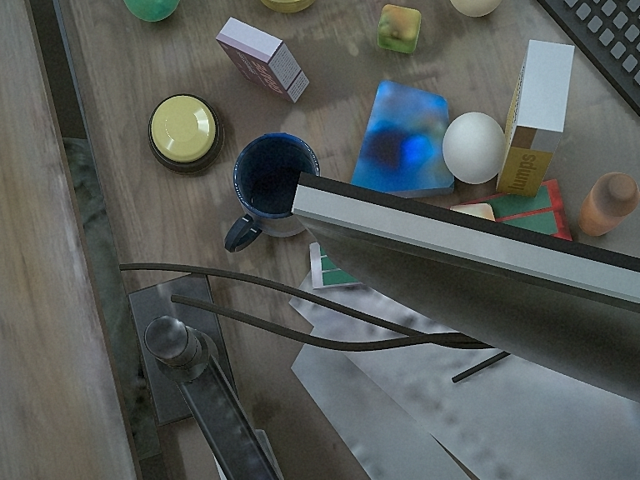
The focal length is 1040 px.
Estimate the distance from the camera to the point at (x=623, y=294). Reply in plain English.
The z-distance from the camera to the point at (x=623, y=294) is 548 millimeters.
depth of the dark blue mug at pixel (x=273, y=197)
Reply in plain English.
The depth of the dark blue mug at pixel (x=273, y=197) is 1059 millimeters.
Estimate how far from the lens the orange-brown bottle at pixel (x=613, y=192) is. Reply in plain English.
Along the camera's viewing axis, the orange-brown bottle at pixel (x=613, y=192) is 918 millimeters out.
